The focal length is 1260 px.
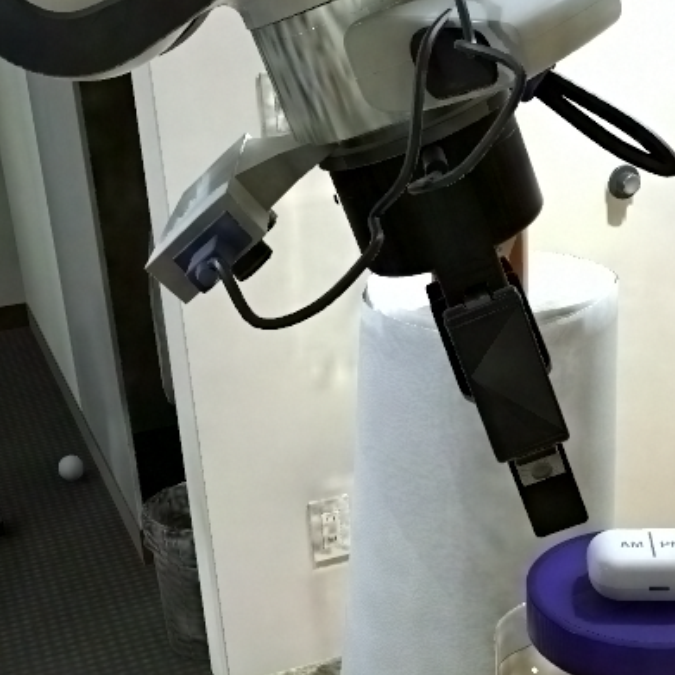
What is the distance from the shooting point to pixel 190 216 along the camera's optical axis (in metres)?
0.446

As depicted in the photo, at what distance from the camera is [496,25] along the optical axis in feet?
1.341

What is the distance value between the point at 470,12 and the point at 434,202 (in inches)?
2.89

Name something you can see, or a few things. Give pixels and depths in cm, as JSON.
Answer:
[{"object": "pill box", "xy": [643, 575], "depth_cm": 58.2}]

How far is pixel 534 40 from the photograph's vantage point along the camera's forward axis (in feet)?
1.345

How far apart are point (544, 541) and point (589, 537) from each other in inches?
2.09

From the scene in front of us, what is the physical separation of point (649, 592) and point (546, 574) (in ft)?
0.187

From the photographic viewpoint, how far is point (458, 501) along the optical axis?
688 mm

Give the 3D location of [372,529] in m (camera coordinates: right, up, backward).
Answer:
(0.020, -0.112, -0.731)

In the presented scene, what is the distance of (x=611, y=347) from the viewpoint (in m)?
0.708

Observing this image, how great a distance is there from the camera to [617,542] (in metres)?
0.603

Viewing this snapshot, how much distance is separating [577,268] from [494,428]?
306 mm

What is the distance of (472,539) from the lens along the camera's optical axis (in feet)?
2.278

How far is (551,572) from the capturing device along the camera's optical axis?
0.624 m

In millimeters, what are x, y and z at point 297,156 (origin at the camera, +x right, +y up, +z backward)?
(-15, 67, -475)
